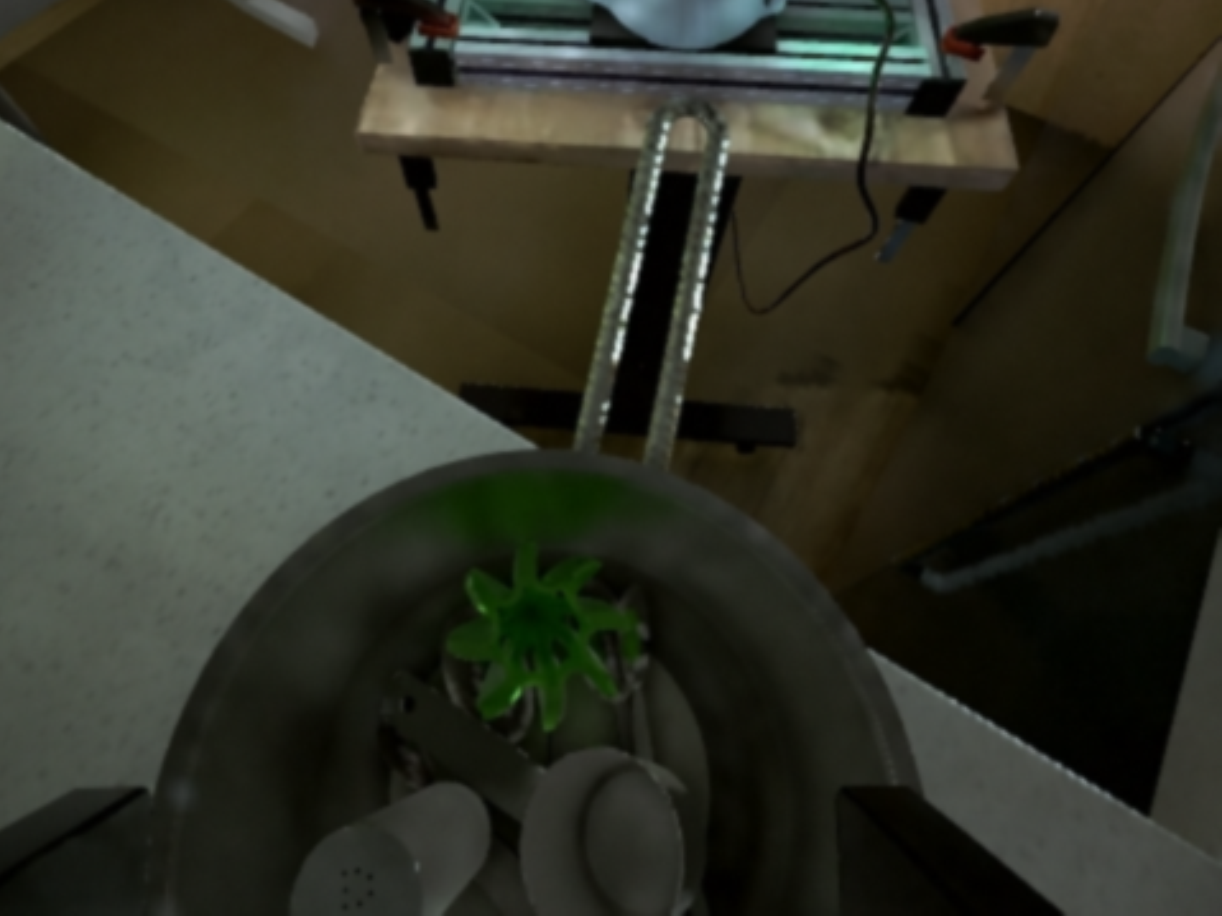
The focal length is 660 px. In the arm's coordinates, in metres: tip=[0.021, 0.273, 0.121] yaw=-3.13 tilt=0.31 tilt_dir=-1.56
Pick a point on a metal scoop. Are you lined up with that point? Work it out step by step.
Metal scoop: pixel (572, 830)
Spot straight below the gripper: (544, 773)
Offset right in the picture ≈ 0.009 m
Offset up in the picture ≈ -0.018 m
Picture right, in the arm's axes = (cos(yaw), sin(yaw)) = (cos(-3.13), sin(-3.13)) = (-1.000, -0.012)
Picture up, in the arm's axes = (-sin(yaw), cos(yaw)) = (0.012, -1.000)
Move = offset right × picture right + offset up × picture up = 0.009 × (-1.000, -0.012) + (-0.018) × (0.012, -1.000) = (-0.009, 0.018) m
Goal = tip + move = (0.021, 0.273) + (-0.009, 0.018) = (0.012, 0.291) m
Length of the move = √((-0.009)² + 0.018²) = 0.02012 m
Lined up (within 0.02 m)? 0.02012 ≥ 0.02, so no
